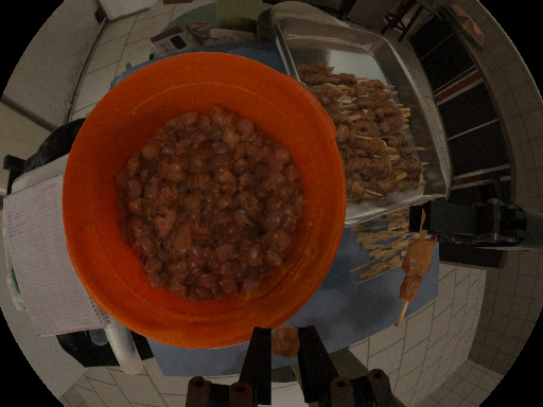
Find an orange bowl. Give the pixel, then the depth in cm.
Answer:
(92,184), 17.9 cm

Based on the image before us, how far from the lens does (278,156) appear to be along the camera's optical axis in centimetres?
26.2

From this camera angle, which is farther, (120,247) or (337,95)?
(337,95)

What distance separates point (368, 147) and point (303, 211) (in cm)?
17.7

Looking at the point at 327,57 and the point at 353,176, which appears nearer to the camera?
the point at 353,176

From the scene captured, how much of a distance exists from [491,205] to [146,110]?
378 mm

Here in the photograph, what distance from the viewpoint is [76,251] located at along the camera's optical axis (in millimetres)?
133

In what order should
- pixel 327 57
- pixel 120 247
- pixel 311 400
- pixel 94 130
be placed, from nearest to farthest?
1. pixel 311 400
2. pixel 94 130
3. pixel 120 247
4. pixel 327 57

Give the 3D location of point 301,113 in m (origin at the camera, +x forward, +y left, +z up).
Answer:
(0.198, -0.032, 0.096)

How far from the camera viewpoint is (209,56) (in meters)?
0.166

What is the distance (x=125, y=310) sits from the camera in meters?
0.146

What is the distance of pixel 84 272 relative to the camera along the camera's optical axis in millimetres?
130

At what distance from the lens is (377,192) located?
315 mm

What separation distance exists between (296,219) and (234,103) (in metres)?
0.178

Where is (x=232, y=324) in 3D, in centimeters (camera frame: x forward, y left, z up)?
(17.7, 4.0, -12.5)

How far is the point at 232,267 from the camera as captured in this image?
237 mm

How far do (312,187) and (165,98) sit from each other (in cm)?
22.0

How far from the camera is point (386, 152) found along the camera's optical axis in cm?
33.6
